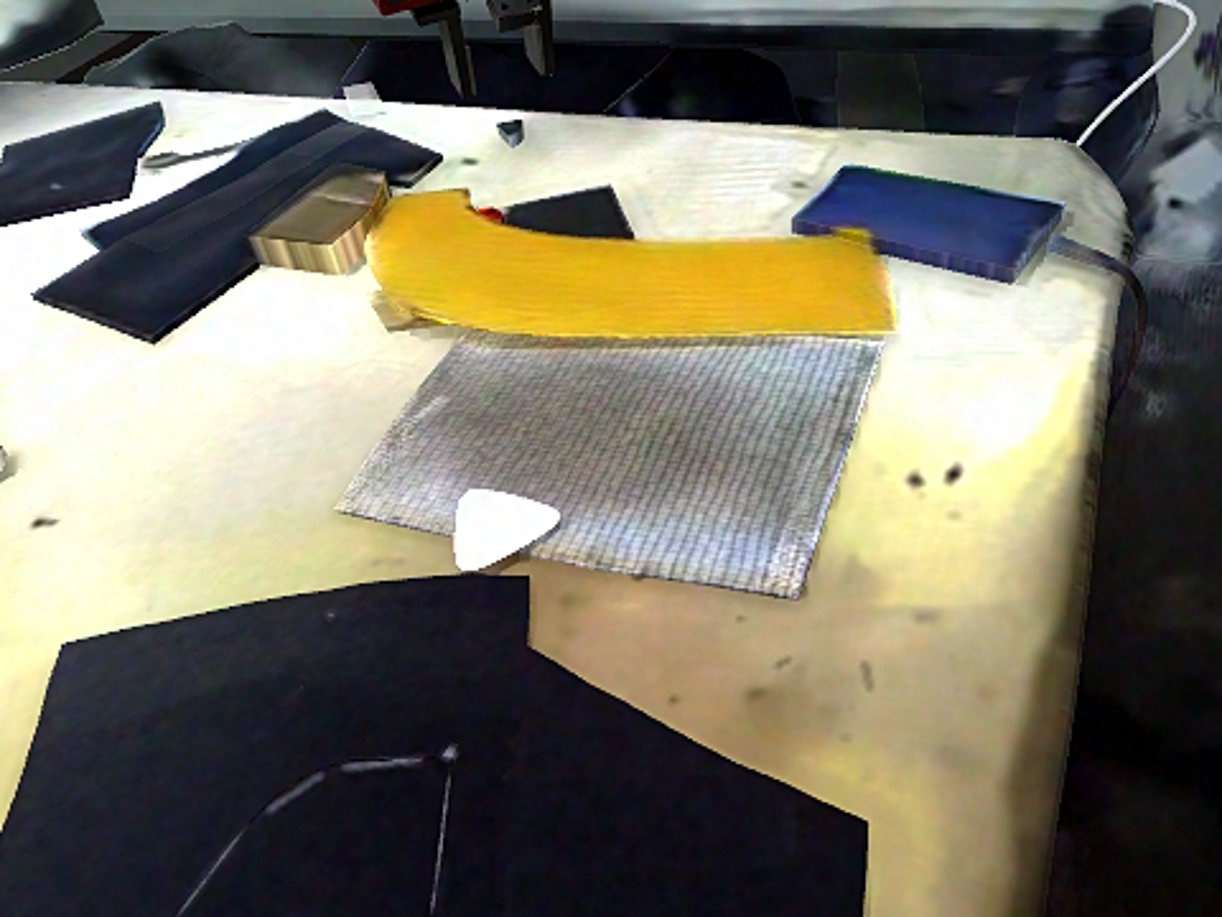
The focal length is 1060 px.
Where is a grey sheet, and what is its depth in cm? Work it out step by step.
Pixel: (500, 408)
Edges: (405, 405), (839, 471)
Size in pixels = √((839 - 405)² + (471 - 405)²) = 439 px
Real size ≈ 21.4 cm
Depth = focal length × real size / size in pixels = 1060 × 21.4 / 439 = 51.7 cm
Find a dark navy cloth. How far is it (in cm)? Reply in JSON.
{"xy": [143, 268], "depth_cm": 65.8}
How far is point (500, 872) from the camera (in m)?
0.338
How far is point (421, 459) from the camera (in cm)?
49.4
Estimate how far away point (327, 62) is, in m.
1.610
